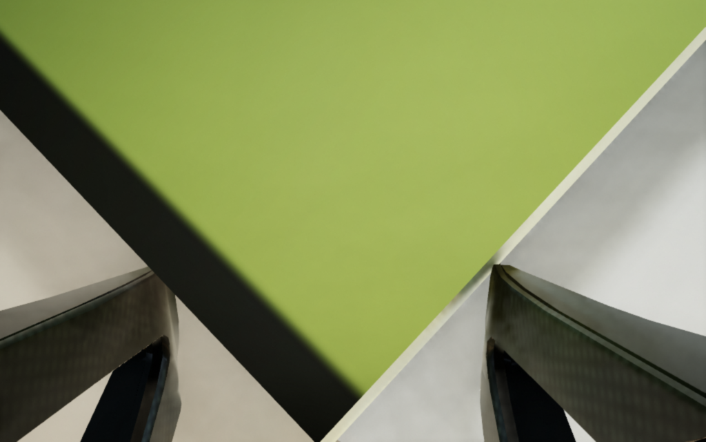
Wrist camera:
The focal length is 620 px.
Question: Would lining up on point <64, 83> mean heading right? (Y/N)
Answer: N.

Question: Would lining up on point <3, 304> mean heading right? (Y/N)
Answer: N.

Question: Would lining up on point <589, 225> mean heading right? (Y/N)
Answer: Y.

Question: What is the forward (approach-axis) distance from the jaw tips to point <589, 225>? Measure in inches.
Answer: Point <589, 225> is 1.8in ahead.

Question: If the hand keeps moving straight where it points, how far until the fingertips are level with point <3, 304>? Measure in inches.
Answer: Estimated 2.3in.

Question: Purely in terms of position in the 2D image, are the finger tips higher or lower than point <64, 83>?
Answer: The finger tips are lower in the 2D image.

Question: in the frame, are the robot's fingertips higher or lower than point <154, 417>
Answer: In the frame, the robot's fingertips appear higher than point <154, 417>.

